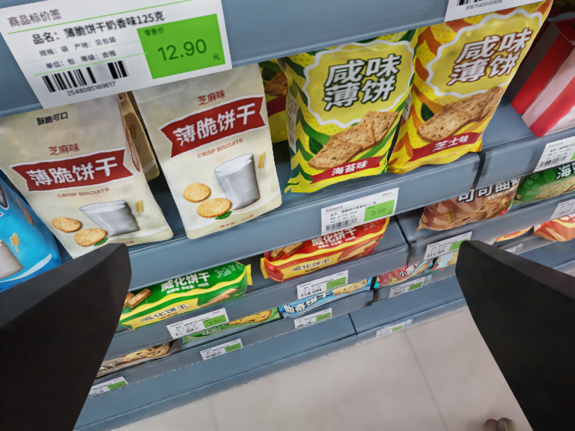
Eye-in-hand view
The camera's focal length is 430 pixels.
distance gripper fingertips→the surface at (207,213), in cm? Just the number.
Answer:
23.3
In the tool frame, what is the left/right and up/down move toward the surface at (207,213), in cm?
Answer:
5.7 left, 7.9 down
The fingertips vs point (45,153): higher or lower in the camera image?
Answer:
lower
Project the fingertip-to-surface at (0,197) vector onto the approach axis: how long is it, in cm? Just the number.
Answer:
18.1
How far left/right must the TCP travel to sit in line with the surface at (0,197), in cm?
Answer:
19.2 left
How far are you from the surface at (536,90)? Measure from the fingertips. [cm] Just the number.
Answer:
41.1
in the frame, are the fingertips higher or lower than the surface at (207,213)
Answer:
lower
